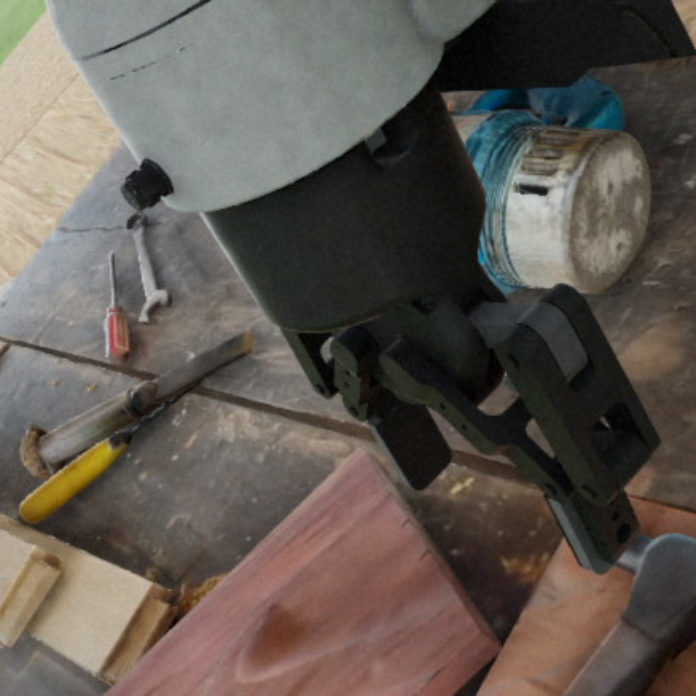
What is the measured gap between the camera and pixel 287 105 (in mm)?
240

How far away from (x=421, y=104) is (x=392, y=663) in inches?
13.78

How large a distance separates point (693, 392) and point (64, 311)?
0.823 meters

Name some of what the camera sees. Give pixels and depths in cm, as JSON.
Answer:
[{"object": "wood handled chisel", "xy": [125, 405], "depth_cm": 90.3}, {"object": "silver combination wrench", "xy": [145, 316], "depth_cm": 104.3}, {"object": "small red wood board", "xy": [367, 607], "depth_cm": 57.0}]

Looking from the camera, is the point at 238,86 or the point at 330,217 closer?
the point at 238,86

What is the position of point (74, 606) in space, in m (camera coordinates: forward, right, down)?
(0.771, -0.213, 0.201)

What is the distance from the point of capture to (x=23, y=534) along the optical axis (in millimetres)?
892

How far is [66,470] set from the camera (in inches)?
35.42

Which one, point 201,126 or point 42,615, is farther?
point 42,615

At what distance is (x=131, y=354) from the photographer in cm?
102.8

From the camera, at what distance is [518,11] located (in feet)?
0.909

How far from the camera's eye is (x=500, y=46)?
0.955 ft

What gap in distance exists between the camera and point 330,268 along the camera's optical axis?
0.270m

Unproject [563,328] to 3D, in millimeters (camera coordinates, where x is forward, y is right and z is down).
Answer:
(264, 55, -5)

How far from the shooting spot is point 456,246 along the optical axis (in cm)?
27.9

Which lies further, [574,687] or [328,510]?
[328,510]

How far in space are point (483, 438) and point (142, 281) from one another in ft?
2.849

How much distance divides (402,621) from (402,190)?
339 millimetres
